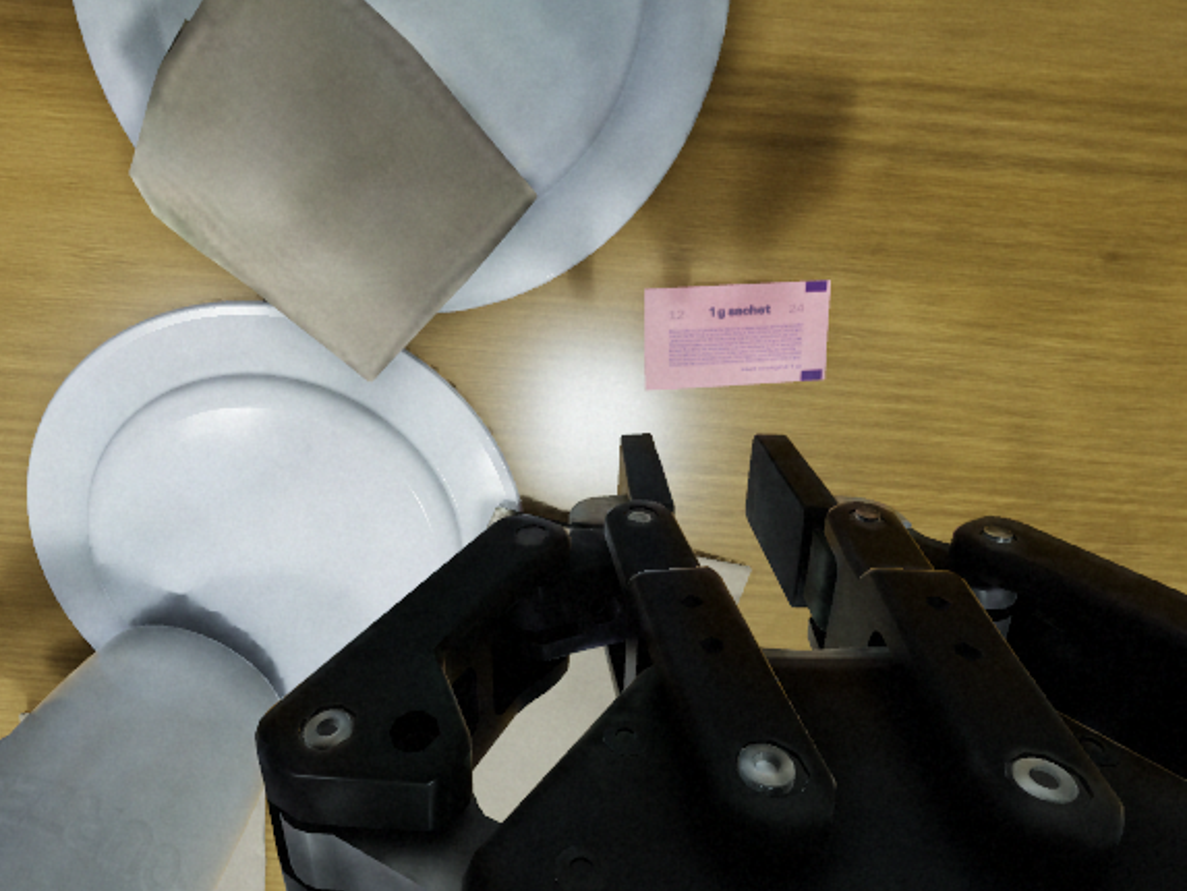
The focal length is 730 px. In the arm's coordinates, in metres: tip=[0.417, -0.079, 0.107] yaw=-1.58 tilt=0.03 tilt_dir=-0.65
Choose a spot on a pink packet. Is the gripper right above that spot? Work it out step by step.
Pink packet: at (680, 347)
Spot straight below the gripper: (647, 366)
Gap right in the picture ≈ 0.011 m
Gap up in the picture ≈ 0.007 m
Picture right, in the arm's axes = (cos(yaw), sin(yaw)) = (cos(-1.58), sin(-1.58)) = (-0.009, -1.000)
Picture up, in the arm's axes = (-sin(yaw), cos(yaw)) = (1.000, -0.009)
Move = gap right × picture right + gap up × picture up = 0.011 × (-0.009, -1.000) + 0.007 × (1.000, -0.009) = (0.007, -0.011) m
Goal = tip + move = (0.417, -0.079) + (0.007, -0.011) = (0.424, -0.090) m
Distance to move = √(0.007² + (-0.011)²) = 0.013 m
Lined up (within 0.02 m)? 0.013 < 0.02, so yes
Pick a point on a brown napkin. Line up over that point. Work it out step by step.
Brown napkin: at (245, 173)
Spot straight below the gripper: (647, 366)
Gap right in the picture ≈ -0.124 m
Gap up in the picture ≈ 0.066 m
Picture right, in the arm's axes = (cos(yaw), sin(yaw)) = (cos(-1.58), sin(-1.58)) = (-0.009, -1.000)
Picture up, in the arm's axes = (-sin(yaw), cos(yaw)) = (1.000, -0.009)
Move = gap right × picture right + gap up × picture up = -0.124 × (-0.009, -1.000) + 0.066 × (1.000, -0.009) = (0.067, 0.123) m
Goal = tip + move = (0.417, -0.079) + (0.067, 0.123) = (0.484, 0.044) m
Distance to move = √(0.067² + 0.123²) = 0.140 m
Lined up before the move (within 0.02 m)? 0.140 ≥ 0.02, so no
